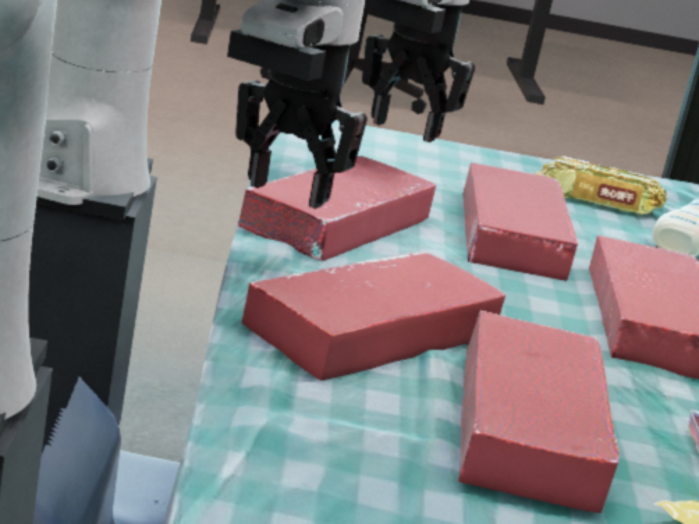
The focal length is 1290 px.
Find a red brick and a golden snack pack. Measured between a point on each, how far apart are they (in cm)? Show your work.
Red brick: pixel (540, 402), depth ≈ 106.0 cm
Golden snack pack: pixel (588, 179), depth ≈ 172.4 cm
Offset in the image plane ≈ 25.4 cm
Depth offset = 172.4 - 106.0 = 66.4 cm
Straight-line distance = √(offset in the image plane² + depth offset²) = √(25.4² + 66.4²) = 71.1 cm
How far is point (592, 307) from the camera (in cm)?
138.9
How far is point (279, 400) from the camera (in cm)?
107.1
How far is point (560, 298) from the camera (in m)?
1.402
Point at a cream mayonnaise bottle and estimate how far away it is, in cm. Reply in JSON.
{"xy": [667, 232], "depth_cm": 159.7}
